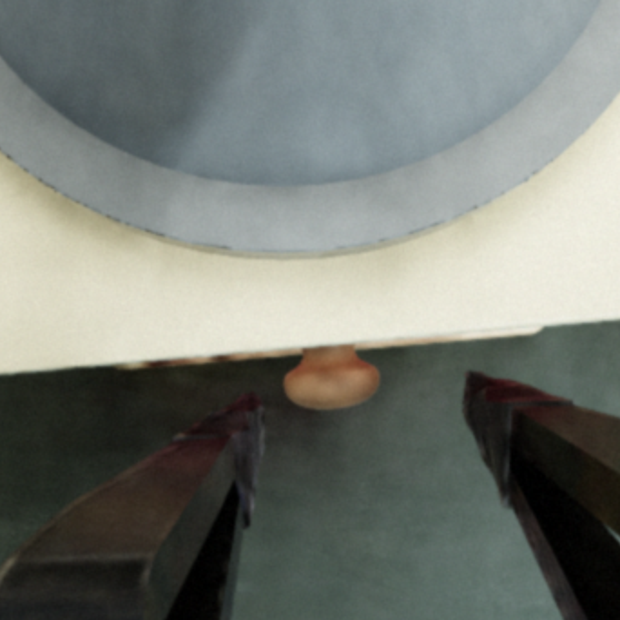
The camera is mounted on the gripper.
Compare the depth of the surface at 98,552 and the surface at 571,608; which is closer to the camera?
surface at 98,552

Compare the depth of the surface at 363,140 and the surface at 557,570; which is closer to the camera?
surface at 363,140

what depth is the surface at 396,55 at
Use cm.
7.8

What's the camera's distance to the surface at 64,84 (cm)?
8.6

